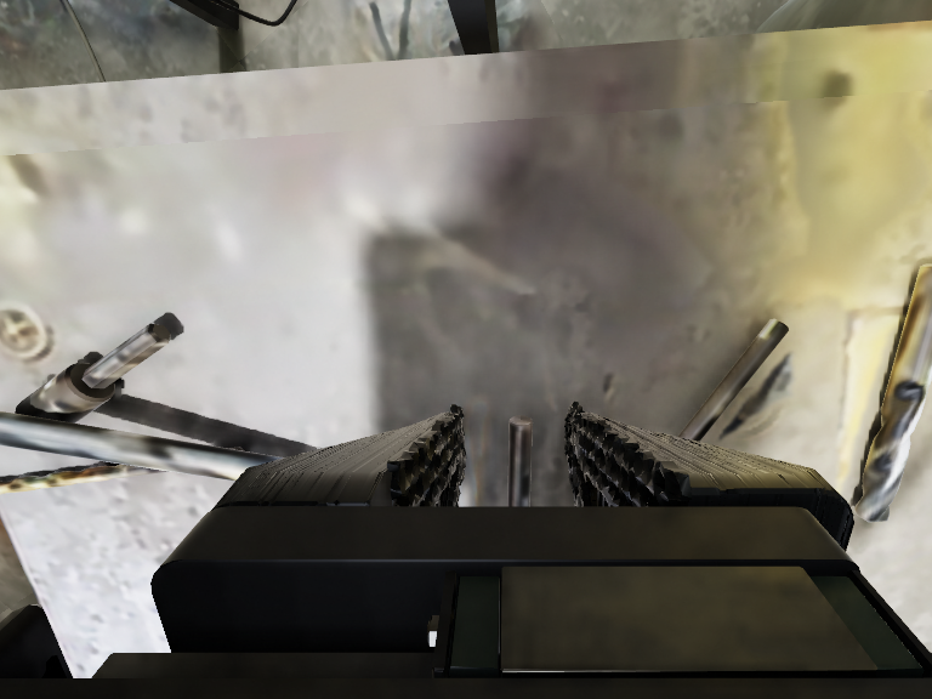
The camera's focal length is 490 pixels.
2 cm forward along the gripper axis — would that still leave it short of the point at (466, 64)?
=> No
How should the jaws travel relative to themselves to get to the point at (795, 91)? Answer in a sentence.
=> Relative to the gripper's fingertips, the point at (795, 91) is positioned 6.6 cm to the right, 8.6 cm up and 0.8 cm forward.
Lateral shift needed to align the end effector with the point at (466, 64)? Answer in a sentence.
=> Seen from the wrist camera, the point at (466, 64) is offset from the fingertips by 1.2 cm to the left.
Lateral offset, tool tip to the point at (874, 310)? Answer in a sentence.
=> The arm's lateral step to align the jaws with the point at (874, 310) is 9.6 cm to the right.
From the fingertips, how far forward (along the gripper axis) is the point at (874, 310)? Answer in a sentence.
=> In the gripper's forward direction, the gap from the tips to the point at (874, 310) measures 0.6 cm.
How much up-down offset separates the point at (466, 64) from the TCP's approach line in the tool frame? Answer in a sentence.
=> On the wrist cam picture, the point at (466, 64) is away from where the fingers aim, vertically, by 9.2 cm up.
